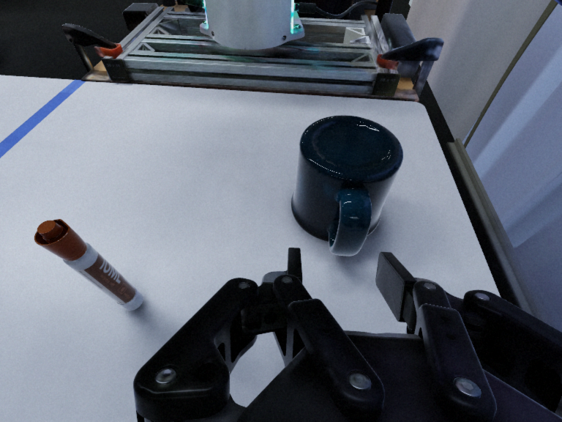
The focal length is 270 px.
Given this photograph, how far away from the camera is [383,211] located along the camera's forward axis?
0.32 m

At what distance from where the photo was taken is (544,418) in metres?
0.07

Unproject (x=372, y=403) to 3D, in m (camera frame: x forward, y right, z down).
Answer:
(0.061, 0.021, 0.043)

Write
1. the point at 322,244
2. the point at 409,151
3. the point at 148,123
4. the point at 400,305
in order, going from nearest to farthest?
the point at 400,305 < the point at 322,244 < the point at 409,151 < the point at 148,123

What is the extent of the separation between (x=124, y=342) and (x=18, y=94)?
19.91 inches

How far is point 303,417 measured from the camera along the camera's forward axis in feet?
0.21

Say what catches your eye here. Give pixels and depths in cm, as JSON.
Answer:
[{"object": "dark teal mug", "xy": [359, 173], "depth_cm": 22.7}, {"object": "marker", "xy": [118, 284], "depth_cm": 21.4}]

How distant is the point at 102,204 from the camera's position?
0.32 m

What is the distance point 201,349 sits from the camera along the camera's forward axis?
7.9cm

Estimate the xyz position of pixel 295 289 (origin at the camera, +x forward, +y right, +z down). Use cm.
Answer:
(11.2, 0.6, 3.2)

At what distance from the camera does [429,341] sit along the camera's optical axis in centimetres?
8.1

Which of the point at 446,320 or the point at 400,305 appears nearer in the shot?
the point at 446,320

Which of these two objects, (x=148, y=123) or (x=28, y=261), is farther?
(x=148, y=123)

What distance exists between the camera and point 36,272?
269mm

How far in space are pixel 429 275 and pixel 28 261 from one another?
0.40 metres

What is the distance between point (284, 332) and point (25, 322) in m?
0.26

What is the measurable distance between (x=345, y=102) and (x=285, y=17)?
16.6 centimetres

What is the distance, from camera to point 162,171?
358 millimetres
